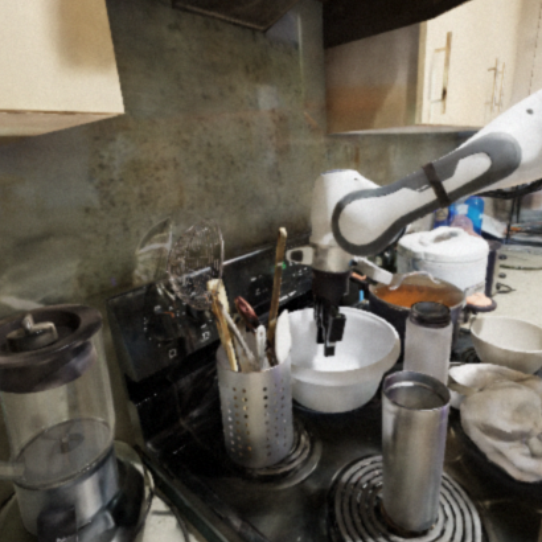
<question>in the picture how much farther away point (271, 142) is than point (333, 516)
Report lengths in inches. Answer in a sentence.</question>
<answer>Compared with point (333, 516), point (271, 142) is farther from the lens by 15.6 inches.</answer>
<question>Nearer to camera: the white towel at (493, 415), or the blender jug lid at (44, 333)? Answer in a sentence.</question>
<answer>The white towel at (493, 415) and the blender jug lid at (44, 333) differ in depth, and the closer of them is the blender jug lid.</answer>
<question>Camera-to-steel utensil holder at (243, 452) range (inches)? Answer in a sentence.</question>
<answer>In camera coordinates, the steel utensil holder at (243, 452) has a depth of 21.9 inches.</answer>
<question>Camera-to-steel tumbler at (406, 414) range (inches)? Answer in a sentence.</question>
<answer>The z-distance from the camera to the steel tumbler at (406, 414) is 15.7 inches.</answer>
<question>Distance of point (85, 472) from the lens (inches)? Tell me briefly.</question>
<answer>The image puts point (85, 472) at a depth of 18.5 inches.</answer>
